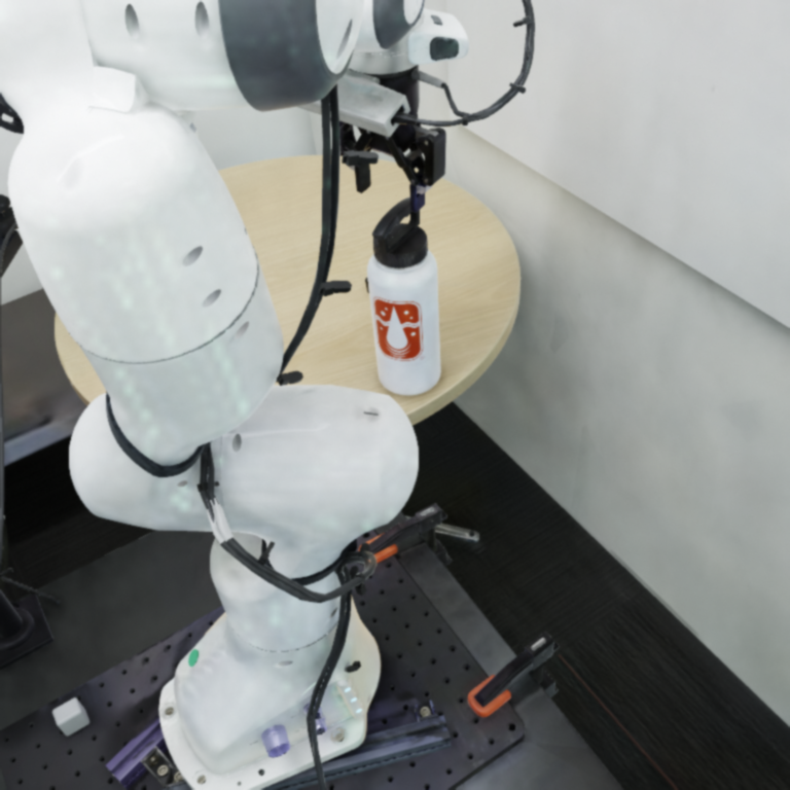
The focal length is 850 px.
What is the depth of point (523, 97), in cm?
129.9
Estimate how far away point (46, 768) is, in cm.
84.4
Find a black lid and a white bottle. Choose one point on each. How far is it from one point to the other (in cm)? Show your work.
Black lid: at (393, 235), depth ≈ 106.9 cm
White bottle: at (420, 361), depth ≈ 115.6 cm
Gap in the image plane ≈ 16.0 cm
Depth gap = 115.6 - 106.9 = 8.7 cm
Distance = √(gap in the image plane² + depth gap²) = √(16.0² + 8.7²) = 18.2 cm
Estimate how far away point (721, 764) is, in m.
1.49
